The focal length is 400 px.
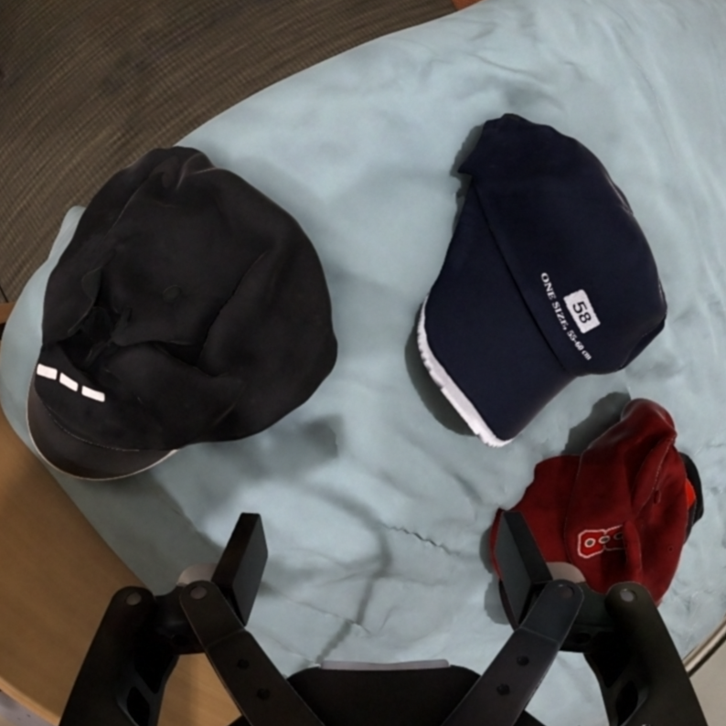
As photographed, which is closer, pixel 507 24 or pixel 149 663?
pixel 149 663

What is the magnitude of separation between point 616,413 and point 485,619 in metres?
0.27

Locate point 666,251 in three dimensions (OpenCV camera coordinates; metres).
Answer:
(0.319, -0.128, 0.331)

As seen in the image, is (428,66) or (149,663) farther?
(428,66)

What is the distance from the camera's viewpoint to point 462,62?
23.2 centimetres

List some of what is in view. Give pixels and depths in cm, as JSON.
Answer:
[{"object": "black cap", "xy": [175, 246], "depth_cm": 20.0}]

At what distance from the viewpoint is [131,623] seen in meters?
0.07

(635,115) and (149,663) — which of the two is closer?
(149,663)

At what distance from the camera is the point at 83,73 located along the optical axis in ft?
2.52

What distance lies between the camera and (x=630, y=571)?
24.0 cm

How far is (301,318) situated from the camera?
0.22 meters

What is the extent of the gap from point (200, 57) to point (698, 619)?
1.96 meters

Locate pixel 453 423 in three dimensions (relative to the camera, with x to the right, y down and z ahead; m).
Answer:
(0.072, 0.048, 0.310)

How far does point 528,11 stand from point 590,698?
42.09 inches

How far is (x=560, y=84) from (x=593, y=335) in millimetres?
220

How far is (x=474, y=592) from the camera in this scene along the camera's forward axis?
1.195 ft

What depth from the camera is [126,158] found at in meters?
0.87

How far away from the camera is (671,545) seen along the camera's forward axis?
0.774 feet
